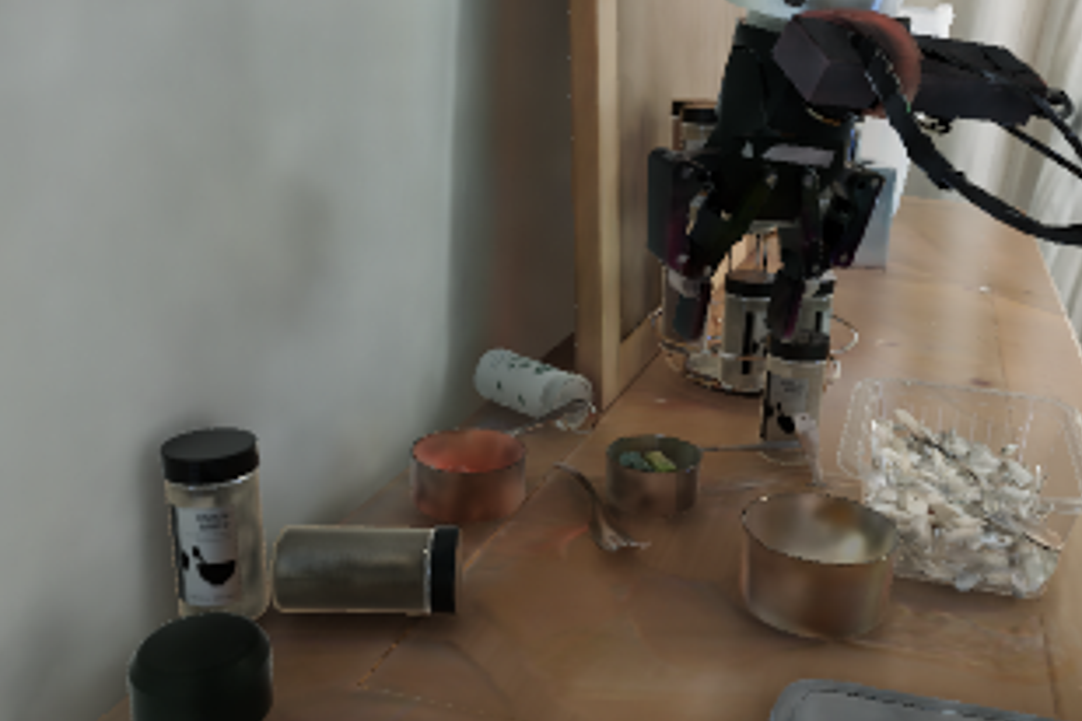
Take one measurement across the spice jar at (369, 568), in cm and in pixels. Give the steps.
True size ≈ 7.7 cm
Endpoints: (270, 568), (430, 568)
Size in pixels = 430 - 270 = 160 px
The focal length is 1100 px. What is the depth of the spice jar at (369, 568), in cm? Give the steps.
Depth = focal length · true size / size in pixels = 1100 · 7.7 / 160 = 52.9 cm
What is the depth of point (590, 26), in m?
0.771
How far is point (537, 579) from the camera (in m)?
0.600
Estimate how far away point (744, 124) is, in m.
0.557
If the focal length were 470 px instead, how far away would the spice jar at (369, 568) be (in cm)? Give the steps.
Depth = focal length · true size / size in pixels = 470 · 7.7 / 160 = 22.6 cm
